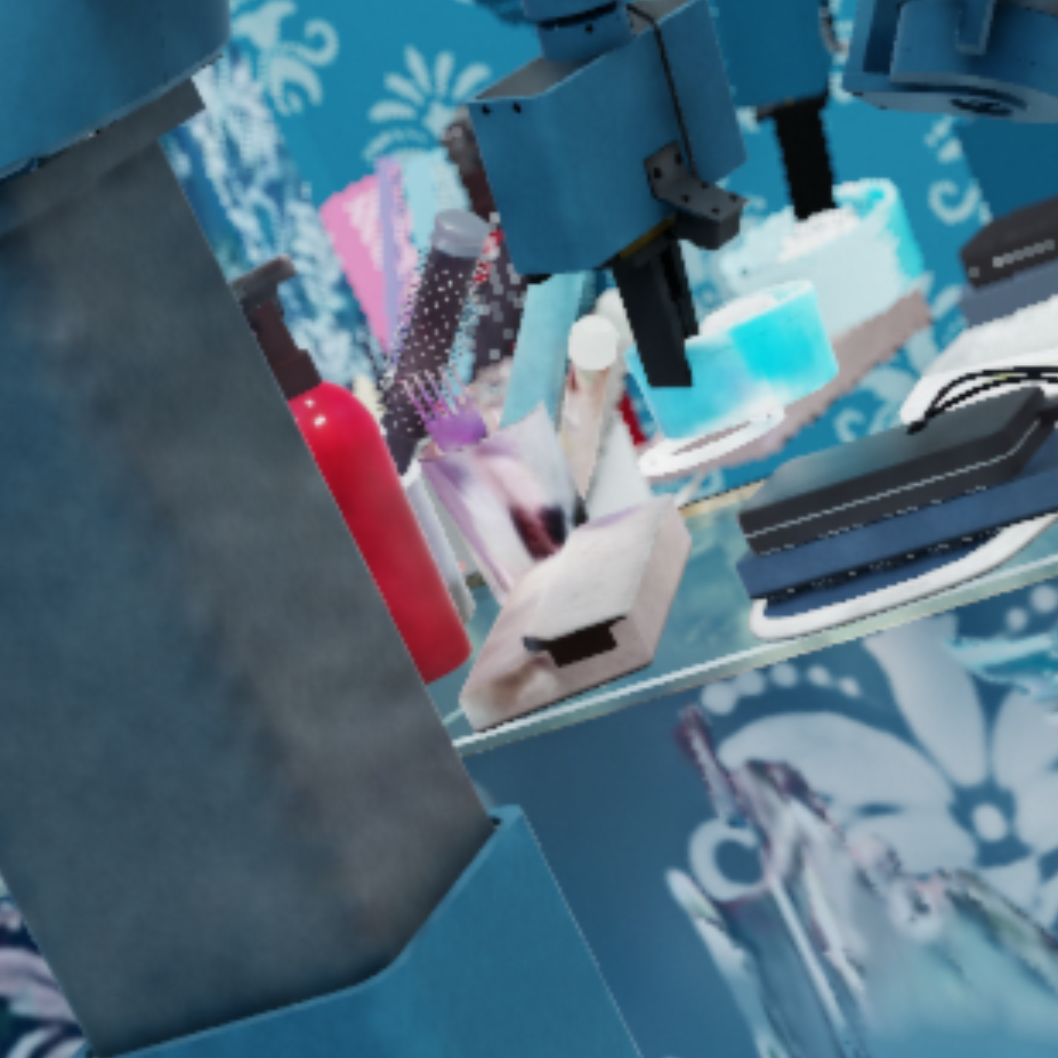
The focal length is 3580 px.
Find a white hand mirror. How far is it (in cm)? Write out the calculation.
Location: (789, 621)
Endpoints: (750, 628), (1026, 547)
Span in the image = sqrt((1026 - 750)^2 + (628 - 547)^2) = 288 px
True span ≈ 13.0 cm
Distance = focal length * true span / span in the image = 3580 * 13.0 / 288 = 161.6 cm
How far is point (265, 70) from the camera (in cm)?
181.8
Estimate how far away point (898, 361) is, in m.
1.769
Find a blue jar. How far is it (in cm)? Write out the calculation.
Location: (775, 326)
Endpoints: (650, 407), (827, 336)
Span in the image = sqrt((827 - 650)^2 + (407 - 336)^2) = 191 px
True span ≈ 9.0 cm
Distance = focal length * true span / span in the image = 3580 * 9.0 / 191 = 168.7 cm
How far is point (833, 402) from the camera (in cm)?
178.8
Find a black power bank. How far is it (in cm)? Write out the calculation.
Location: (991, 439)
Endpoints: (937, 393), (983, 485)
Span in the image = sqrt((983 - 937)^2 + (485 - 393)^2) = 103 px
True span ≈ 4.4 cm
Distance = focal length * true span / span in the image = 3580 * 4.4 / 103 = 152.9 cm
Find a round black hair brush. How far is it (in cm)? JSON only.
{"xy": [433, 299], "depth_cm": 176.0}
